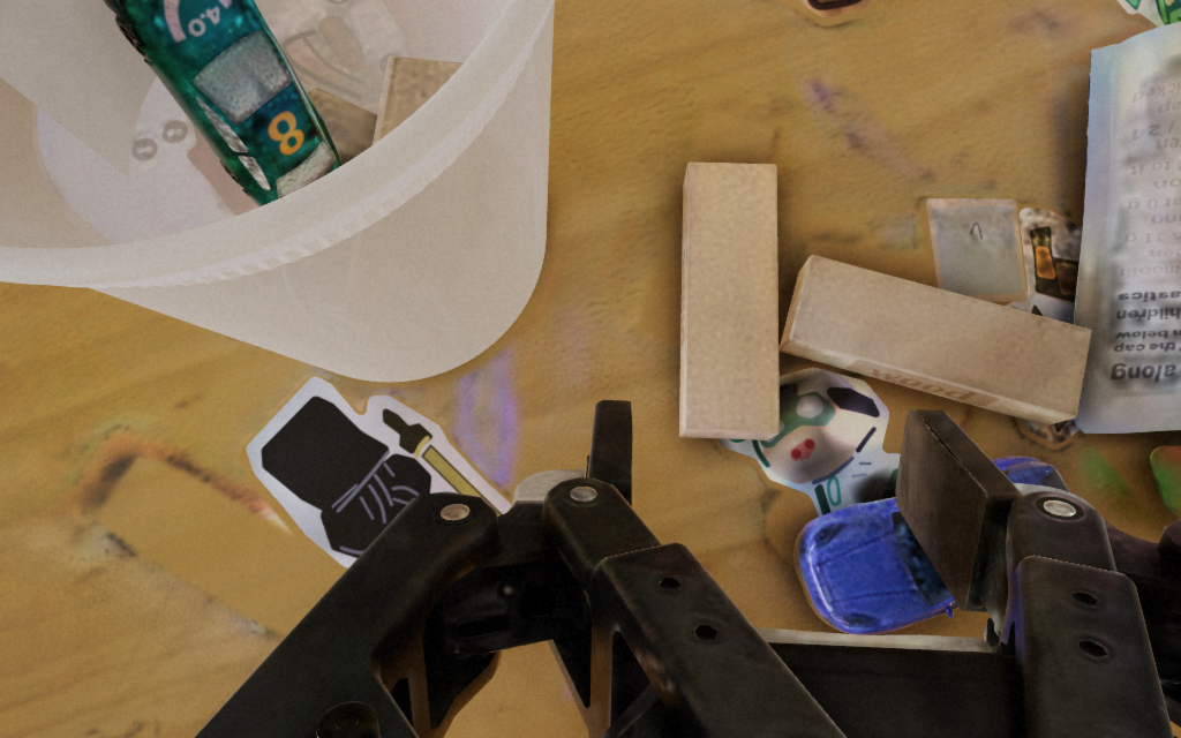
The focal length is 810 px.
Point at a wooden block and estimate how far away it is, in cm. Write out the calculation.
Position in the image: (850, 331)
Edge pixels: (791, 302), (1082, 381)
Size in pixels = √((1082 - 791)² + (381 - 302)²) = 302 px
Real size ≈ 7.7 cm
Depth = focal length · real size / size in pixels = 810 · 7.7 / 302 = 20.7 cm
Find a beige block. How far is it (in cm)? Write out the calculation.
Position in the image: (727, 257)
Edge pixels: (729, 162), (729, 439)
Size in pixels = 439 - 162 = 277 px
Real size ≈ 7.7 cm
Depth = focal length · real size / size in pixels = 810 · 7.7 / 277 = 22.5 cm
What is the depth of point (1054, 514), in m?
0.116
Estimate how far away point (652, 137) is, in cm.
24.3
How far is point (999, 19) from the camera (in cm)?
24.9
